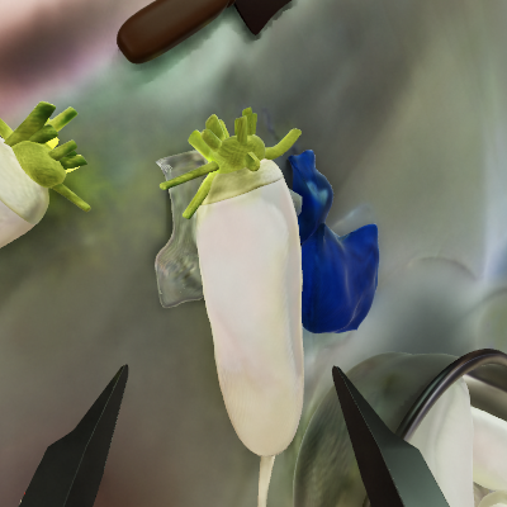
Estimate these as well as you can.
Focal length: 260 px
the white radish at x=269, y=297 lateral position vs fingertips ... Right by 1.0 inches.
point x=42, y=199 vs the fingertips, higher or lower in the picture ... Higher.
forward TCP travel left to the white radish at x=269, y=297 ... 1.8 inches.
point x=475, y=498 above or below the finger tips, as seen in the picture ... Below.
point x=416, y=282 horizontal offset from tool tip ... Right by 10.3 inches.
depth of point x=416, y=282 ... 14.4 inches.
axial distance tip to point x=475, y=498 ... 0.6 inches.
